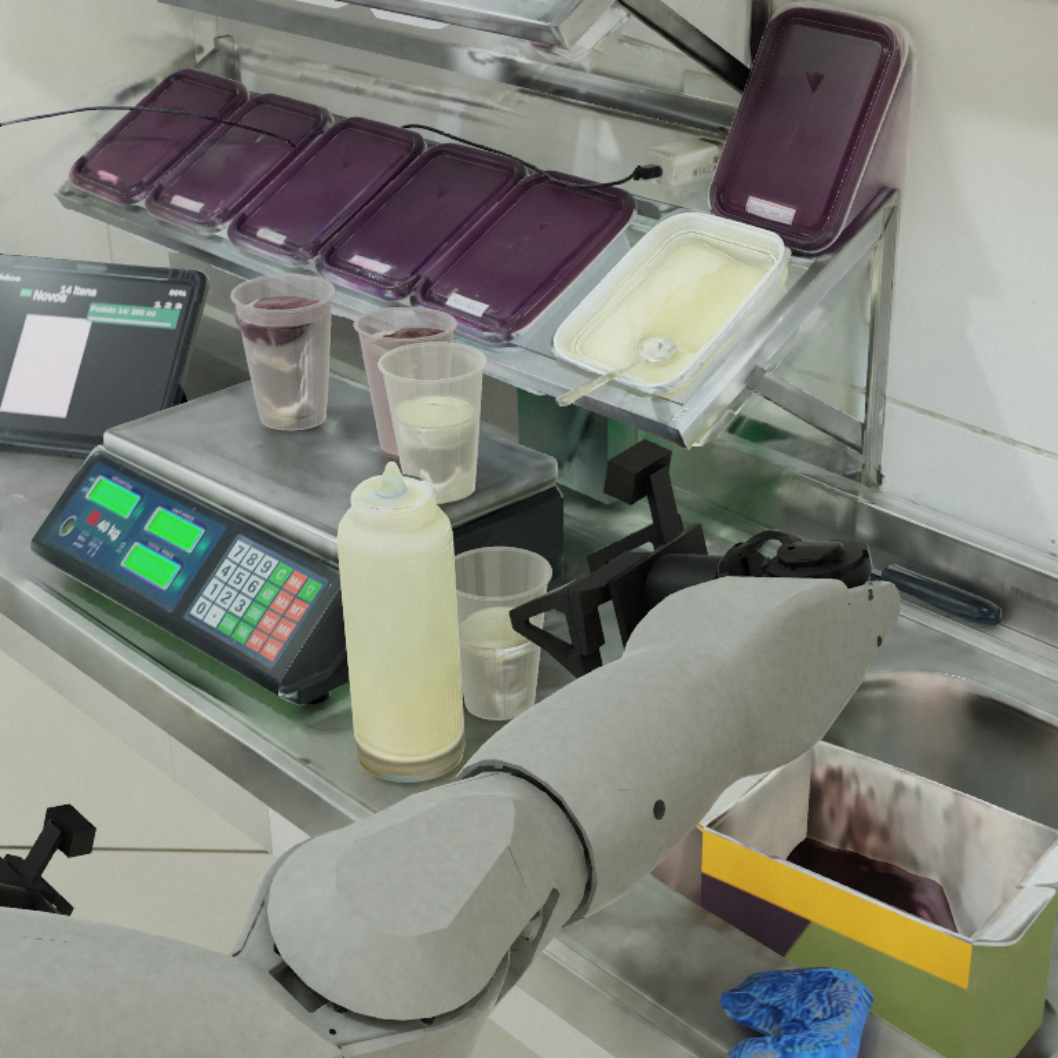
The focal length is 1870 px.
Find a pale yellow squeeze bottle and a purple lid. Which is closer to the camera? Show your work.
Pale yellow squeeze bottle: pixel (383, 624), depth ≈ 122.4 cm
Purple lid: pixel (790, 192), depth ≈ 142.6 cm
Depths: 122.4 < 142.6
Answer: pale yellow squeeze bottle
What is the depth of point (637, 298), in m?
1.468
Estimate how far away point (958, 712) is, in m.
1.408
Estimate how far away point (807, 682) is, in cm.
106.2
